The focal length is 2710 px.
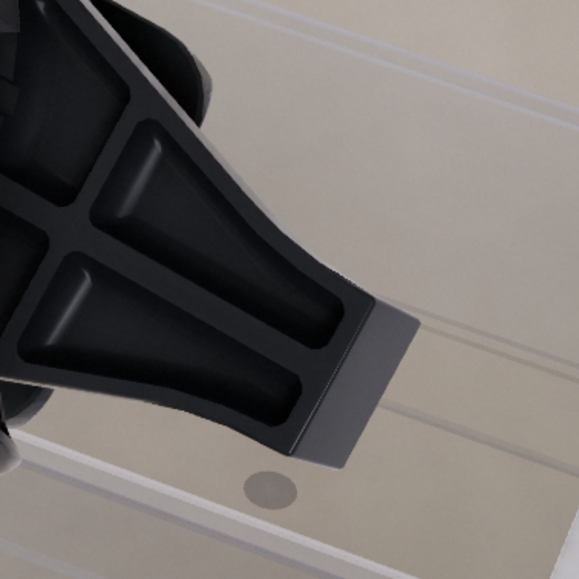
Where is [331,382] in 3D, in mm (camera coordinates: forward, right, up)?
(294, 5, -10)

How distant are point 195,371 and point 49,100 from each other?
0.121ft

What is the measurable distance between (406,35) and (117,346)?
0.60 meters

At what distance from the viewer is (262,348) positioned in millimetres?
296

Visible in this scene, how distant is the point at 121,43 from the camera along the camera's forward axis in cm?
31.1

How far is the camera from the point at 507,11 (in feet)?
3.00

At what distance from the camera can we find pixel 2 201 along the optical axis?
308 millimetres

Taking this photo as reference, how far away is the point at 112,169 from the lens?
0.30m

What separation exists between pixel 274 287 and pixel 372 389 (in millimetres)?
17

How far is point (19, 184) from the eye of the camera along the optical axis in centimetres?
30.8

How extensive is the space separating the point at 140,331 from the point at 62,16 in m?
0.04

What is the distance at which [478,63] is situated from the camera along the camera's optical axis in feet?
2.91

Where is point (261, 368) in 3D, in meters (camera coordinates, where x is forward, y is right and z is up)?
(0.301, -0.003, -0.009)

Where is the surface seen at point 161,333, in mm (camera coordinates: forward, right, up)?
(306, -14, -5)

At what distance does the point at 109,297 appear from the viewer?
1.011 ft

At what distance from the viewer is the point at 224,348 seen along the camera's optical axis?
0.992 feet

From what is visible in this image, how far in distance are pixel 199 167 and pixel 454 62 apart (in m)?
0.59
